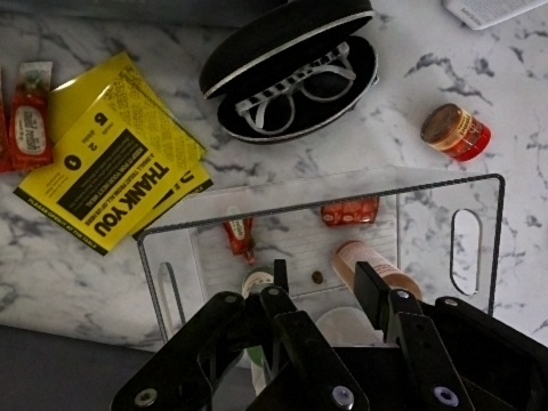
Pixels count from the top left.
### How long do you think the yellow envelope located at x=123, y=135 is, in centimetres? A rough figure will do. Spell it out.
Sixteen centimetres.

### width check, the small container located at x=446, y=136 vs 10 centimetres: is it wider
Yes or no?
No.

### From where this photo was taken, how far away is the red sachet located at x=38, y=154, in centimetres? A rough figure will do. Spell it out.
Twenty-four centimetres.

